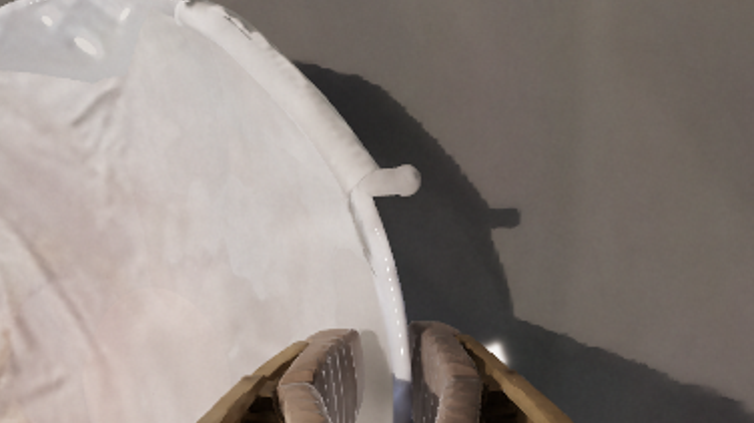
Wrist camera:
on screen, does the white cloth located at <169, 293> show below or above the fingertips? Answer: above
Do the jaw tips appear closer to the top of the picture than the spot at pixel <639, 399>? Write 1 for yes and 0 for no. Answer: 1
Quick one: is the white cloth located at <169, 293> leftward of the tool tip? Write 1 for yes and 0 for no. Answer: 1
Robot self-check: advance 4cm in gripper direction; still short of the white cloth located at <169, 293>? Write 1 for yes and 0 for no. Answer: 1
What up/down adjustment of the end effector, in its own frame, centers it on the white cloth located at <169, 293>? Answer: down: 1.6cm
